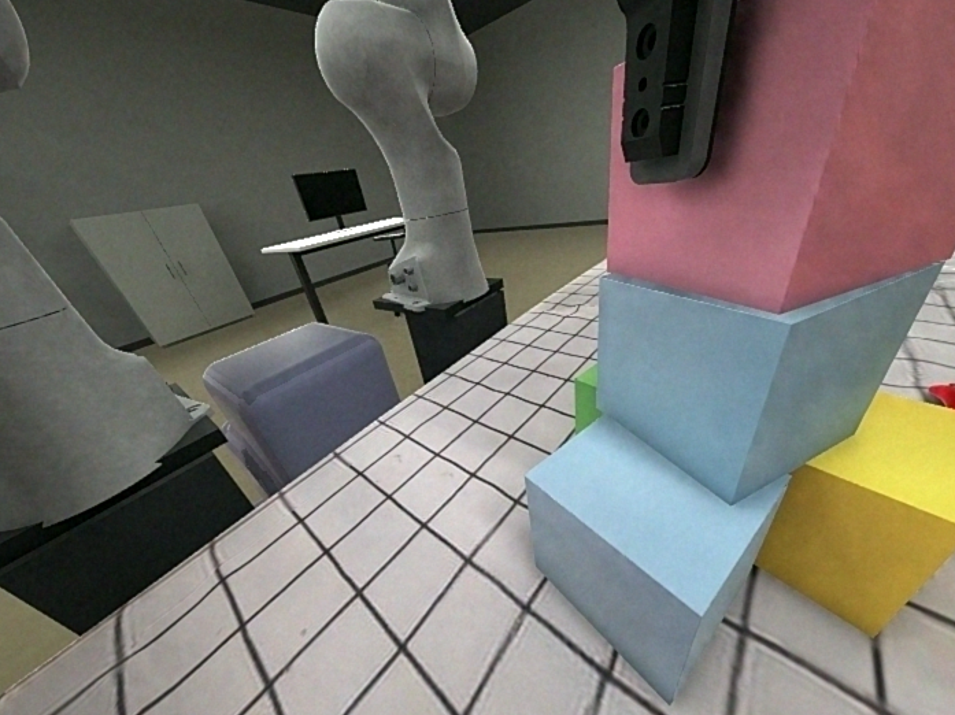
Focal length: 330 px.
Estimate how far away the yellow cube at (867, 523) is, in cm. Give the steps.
Actual size ≈ 9.7 cm
Edge pixels: (817, 603), (941, 407)
Apparent size = √((941 - 817)² + (603 - 407)²) = 232 px
Distance = focal length × actual size / apparent size = 330 × 9.7 / 232 = 13.8 cm
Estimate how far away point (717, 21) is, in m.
0.071
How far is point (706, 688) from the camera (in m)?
0.127
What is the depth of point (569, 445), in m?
0.153
